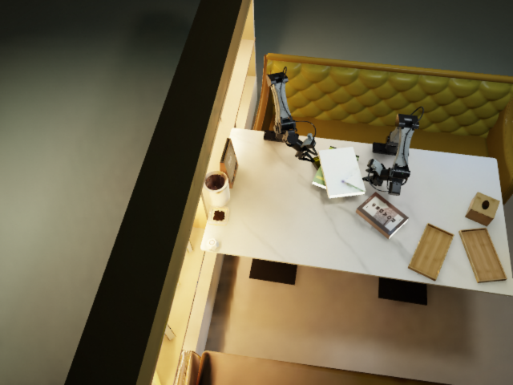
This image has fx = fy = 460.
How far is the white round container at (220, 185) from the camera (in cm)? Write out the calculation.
Actual span ≈ 18.4 cm
Edge pixels: (216, 171), (216, 206)
Apparent span = 206 − 171 = 35 px
Depth = focal length × actual span / apparent span = 460 × 18.4 / 35 = 241.8 cm
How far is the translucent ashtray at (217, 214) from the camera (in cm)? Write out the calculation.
Actual span ≈ 10.3 cm
Edge pixels: (209, 214), (228, 216)
Apparent span = √((228 − 209)² + (216 − 214)²) = 19 px
Depth = focal length × actual span / apparent span = 460 × 10.3 / 19 = 249.4 cm
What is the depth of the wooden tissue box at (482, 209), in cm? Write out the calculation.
Actual span ≈ 13.8 cm
Edge pixels: (477, 222), (488, 196)
Apparent span = √((488 − 477)² + (222 − 196)²) = 28 px
Depth = focal length × actual span / apparent span = 460 × 13.8 / 28 = 226.7 cm
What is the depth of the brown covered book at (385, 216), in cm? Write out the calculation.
Actual span ≈ 21.8 cm
Edge pixels: (365, 201), (399, 228)
Apparent span = √((399 − 365)² + (228 − 201)²) = 43 px
Depth = focal length × actual span / apparent span = 460 × 21.8 / 43 = 233.2 cm
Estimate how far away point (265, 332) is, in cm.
278.6
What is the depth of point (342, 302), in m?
2.872
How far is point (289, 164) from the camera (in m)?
2.543
